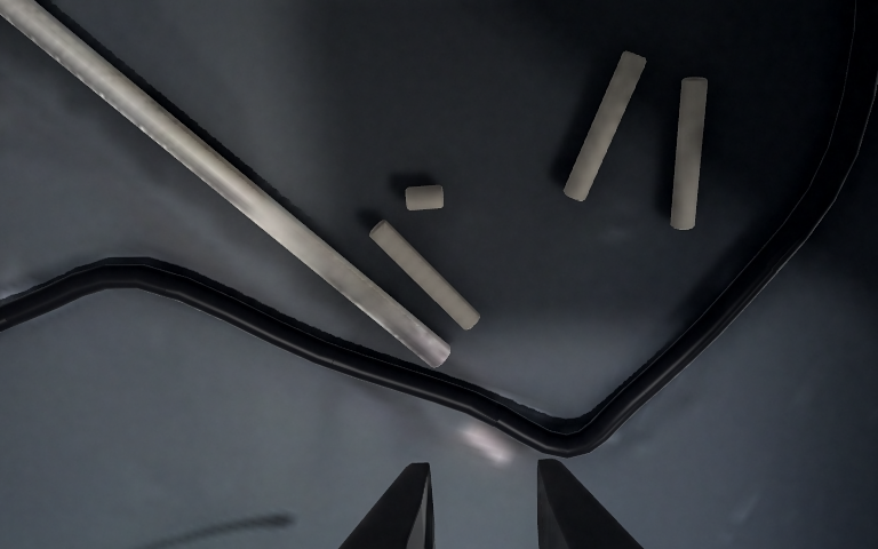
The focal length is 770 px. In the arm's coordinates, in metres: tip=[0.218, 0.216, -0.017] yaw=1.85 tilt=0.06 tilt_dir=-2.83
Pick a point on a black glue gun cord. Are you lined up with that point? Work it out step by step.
Black glue gun cord: pixel (838, 168)
Where the gripper would land: (478, 336)
Offset right in the picture ≈ 0.067 m
Offset up in the picture ≈ 0.034 m
Picture right, in the arm's axes = (cos(yaw), sin(yaw)) = (cos(1.85), sin(1.85)) = (-0.276, 0.961)
Picture up, in the arm's axes = (-sin(yaw), cos(yaw)) = (-0.961, -0.276)
Move = offset right · picture right + offset up · picture up = 0.067 · (-0.276, 0.961) + 0.034 · (-0.961, -0.276) = (-0.051, 0.055) m
Goal = tip + move = (0.218, 0.216) + (-0.051, 0.055) = (0.167, 0.271) m
Length of the move = √((-0.051)² + 0.055²) = 0.075 m
Lined up (within 0.02 m)? 0.075 ≥ 0.02, so no
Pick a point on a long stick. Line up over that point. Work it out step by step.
Long stick: pixel (348, 273)
Where the gripper would land: (478, 336)
Offset right in the picture ≈ -0.025 m
Offset up in the picture ≈ 0.018 m
Picture right, in the arm's axes = (cos(yaw), sin(yaw)) = (cos(1.85), sin(1.85)) = (-0.276, 0.961)
Picture up, in the arm's axes = (-sin(yaw), cos(yaw)) = (-0.961, -0.276)
Move = offset right · picture right + offset up · picture up = -0.025 · (-0.276, 0.961) + 0.018 · (-0.961, -0.276) = (-0.010, -0.029) m
Goal = tip + move = (0.218, 0.216) + (-0.010, -0.029) = (0.208, 0.187) m
Length of the move = √((-0.010)² + (-0.029)²) = 0.031 m
Lined up before the move (within 0.02 m)? 0.031 ≥ 0.02, so no
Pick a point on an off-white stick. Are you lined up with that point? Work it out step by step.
Off-white stick: pixel (619, 101)
Where the gripper would land: (478, 336)
Offset right in the picture ≈ 0.026 m
Offset up in the picture ≈ 0.049 m
Picture right, in the arm's axes = (cos(yaw), sin(yaw)) = (cos(1.85), sin(1.85)) = (-0.276, 0.961)
Picture up, in the arm's axes = (-sin(yaw), cos(yaw)) = (-0.961, -0.276)
Move = offset right · picture right + offset up · picture up = 0.026 · (-0.276, 0.961) + 0.049 · (-0.961, -0.276) = (-0.054, 0.011) m
Goal = tip + move = (0.218, 0.216) + (-0.054, 0.011) = (0.164, 0.227) m
Length of the move = √((-0.054)² + 0.011²) = 0.055 m
Lined up (within 0.02 m)? 0.055 ≥ 0.02, so no
